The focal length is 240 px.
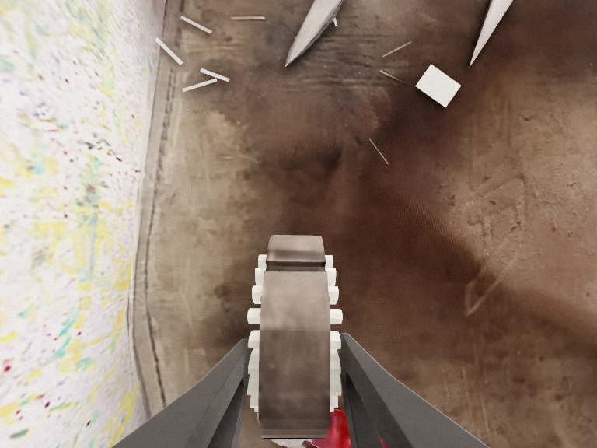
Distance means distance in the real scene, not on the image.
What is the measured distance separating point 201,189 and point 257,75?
103 mm

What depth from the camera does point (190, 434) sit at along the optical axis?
0.160ft

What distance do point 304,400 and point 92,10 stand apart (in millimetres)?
243

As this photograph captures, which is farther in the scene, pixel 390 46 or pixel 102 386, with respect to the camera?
pixel 390 46

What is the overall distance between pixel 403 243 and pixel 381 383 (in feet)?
0.480

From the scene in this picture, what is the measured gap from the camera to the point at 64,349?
0.440 ft

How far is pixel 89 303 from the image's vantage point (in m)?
0.149

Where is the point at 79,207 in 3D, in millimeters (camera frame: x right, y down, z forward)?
(-131, -10, 141)

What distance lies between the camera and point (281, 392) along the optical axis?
0.087m

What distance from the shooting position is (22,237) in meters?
0.113

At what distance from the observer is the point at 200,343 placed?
0.191 m

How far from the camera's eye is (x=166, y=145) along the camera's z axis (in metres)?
0.191

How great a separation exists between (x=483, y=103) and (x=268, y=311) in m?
0.235

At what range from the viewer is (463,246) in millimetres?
192

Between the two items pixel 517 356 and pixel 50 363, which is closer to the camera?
pixel 50 363

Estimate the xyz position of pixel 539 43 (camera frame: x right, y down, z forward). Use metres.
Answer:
(0.199, -0.149, 0.194)
